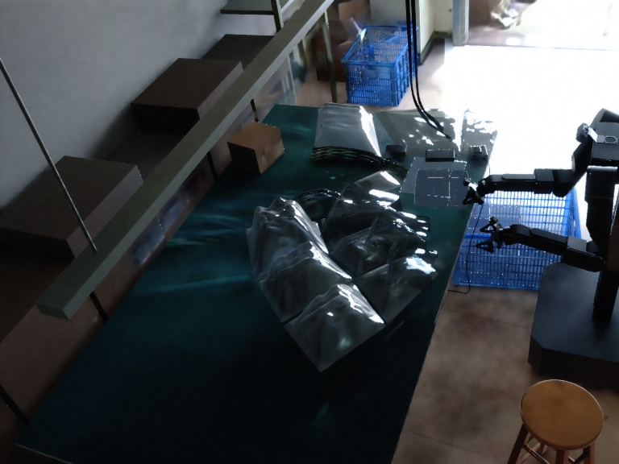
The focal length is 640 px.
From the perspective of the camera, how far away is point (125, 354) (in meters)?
2.75

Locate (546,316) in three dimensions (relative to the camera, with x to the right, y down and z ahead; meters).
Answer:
(1.174, 0.422, 3.186)

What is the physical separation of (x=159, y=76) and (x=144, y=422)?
2.16 metres

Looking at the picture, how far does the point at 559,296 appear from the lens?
326.7 cm

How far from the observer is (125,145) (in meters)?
3.62

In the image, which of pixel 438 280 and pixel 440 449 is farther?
pixel 440 449

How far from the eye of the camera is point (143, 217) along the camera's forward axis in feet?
5.94

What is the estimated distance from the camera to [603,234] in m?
2.55

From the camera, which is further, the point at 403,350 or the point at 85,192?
the point at 85,192

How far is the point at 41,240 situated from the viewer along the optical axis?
2.76 metres

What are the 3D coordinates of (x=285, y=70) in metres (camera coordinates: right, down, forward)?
(-0.161, -1.097, 4.358)

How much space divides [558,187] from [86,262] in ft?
7.11

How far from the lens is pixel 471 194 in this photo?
120.76 inches

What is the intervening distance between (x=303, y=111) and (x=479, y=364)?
6.075 ft

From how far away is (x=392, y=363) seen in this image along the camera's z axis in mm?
2506

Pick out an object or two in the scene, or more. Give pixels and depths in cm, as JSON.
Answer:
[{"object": "blue plastic crate", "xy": [467, 238], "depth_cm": 348.4}, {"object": "wooden stool", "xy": [575, 411], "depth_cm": 241.1}, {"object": "carton", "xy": [263, 149], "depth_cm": 354.3}]

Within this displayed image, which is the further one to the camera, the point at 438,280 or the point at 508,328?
the point at 508,328

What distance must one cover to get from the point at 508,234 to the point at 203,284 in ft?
4.54
